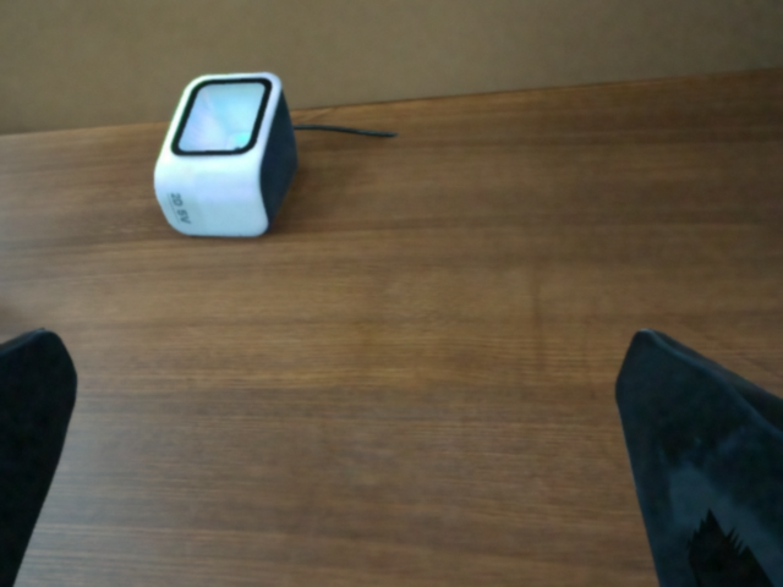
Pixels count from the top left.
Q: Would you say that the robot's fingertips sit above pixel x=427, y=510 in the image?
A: yes
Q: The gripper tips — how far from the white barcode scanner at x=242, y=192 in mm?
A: 335 mm
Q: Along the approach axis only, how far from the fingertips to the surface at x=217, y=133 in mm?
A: 376 mm
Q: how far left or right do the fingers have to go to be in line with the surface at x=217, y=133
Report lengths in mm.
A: left: 143 mm
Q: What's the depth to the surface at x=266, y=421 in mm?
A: 294 mm
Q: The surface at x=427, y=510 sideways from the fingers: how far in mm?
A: right: 24 mm
